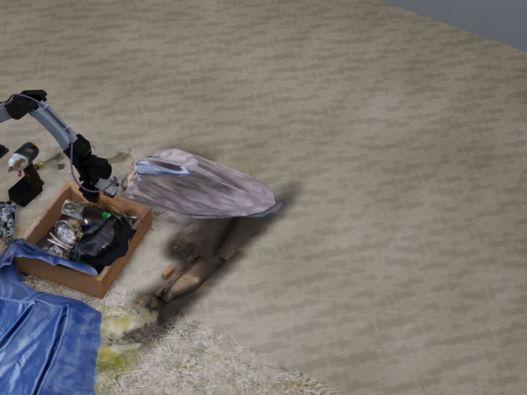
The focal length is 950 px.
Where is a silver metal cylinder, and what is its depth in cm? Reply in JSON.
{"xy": [69, 208], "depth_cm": 352.9}
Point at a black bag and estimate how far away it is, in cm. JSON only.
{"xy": [99, 254], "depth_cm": 329.8}
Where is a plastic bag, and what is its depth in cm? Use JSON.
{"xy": [189, 194], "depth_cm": 357.1}
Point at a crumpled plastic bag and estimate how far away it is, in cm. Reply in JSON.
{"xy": [63, 232], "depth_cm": 344.2}
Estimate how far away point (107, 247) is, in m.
3.315
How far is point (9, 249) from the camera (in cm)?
332.3
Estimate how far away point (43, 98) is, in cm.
327.4
